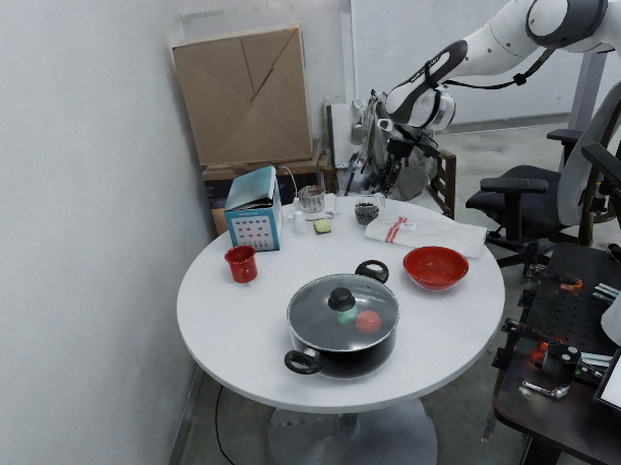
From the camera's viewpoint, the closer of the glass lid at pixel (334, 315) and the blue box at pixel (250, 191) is the glass lid.
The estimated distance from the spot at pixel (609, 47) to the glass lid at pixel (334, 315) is 2.3ft.
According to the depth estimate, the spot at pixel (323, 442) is 5.1ft from the camera.
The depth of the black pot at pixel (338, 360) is 2.8ft.
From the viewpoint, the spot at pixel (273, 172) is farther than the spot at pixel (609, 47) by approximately 2.0ft.
